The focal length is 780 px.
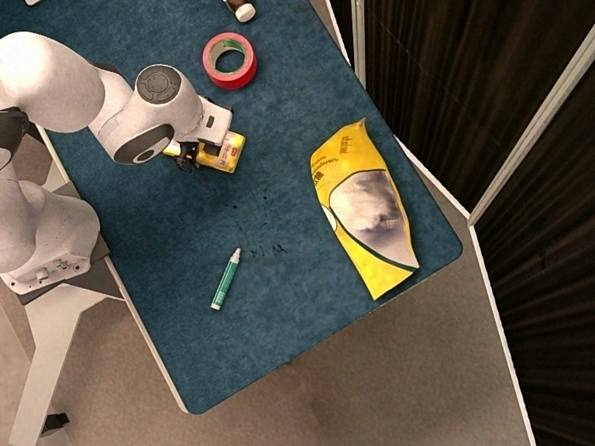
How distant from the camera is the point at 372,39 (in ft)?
5.787

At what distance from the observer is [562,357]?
1.519m

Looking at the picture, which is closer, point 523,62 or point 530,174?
point 523,62

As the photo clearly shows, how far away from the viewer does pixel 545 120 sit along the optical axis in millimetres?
1231

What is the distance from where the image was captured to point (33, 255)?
144.1 centimetres

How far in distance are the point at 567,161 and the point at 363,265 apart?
1.392ft

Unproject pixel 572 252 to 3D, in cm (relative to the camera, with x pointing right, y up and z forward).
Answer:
(45.6, -4.8, 128.4)

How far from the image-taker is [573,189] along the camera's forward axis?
119.7cm

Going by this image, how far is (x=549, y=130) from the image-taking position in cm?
124.5

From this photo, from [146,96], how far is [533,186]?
2.344ft

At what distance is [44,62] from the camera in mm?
941

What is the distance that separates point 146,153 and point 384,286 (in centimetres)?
50.4

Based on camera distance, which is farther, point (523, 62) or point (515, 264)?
point (515, 264)

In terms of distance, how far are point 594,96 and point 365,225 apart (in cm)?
52.4

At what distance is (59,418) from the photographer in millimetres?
2158

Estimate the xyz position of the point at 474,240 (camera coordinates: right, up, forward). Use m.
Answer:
(0.489, -0.048, 2.145)

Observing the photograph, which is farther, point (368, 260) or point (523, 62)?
point (368, 260)
